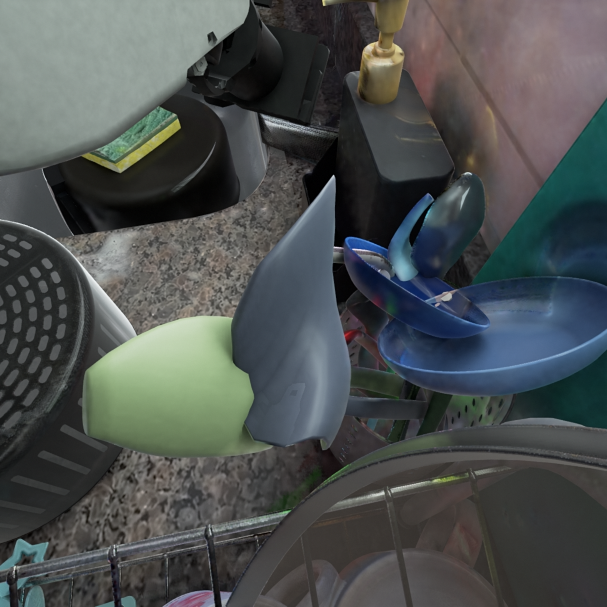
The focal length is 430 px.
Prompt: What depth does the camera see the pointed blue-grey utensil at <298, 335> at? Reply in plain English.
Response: Maybe 4.7 inches.

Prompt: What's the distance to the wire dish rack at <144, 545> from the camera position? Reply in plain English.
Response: It's roughly 5.1 inches from the lens.

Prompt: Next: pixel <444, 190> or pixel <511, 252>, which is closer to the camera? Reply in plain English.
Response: pixel <444, 190>

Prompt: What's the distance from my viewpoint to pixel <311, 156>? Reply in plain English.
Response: Maybe 18.6 inches.

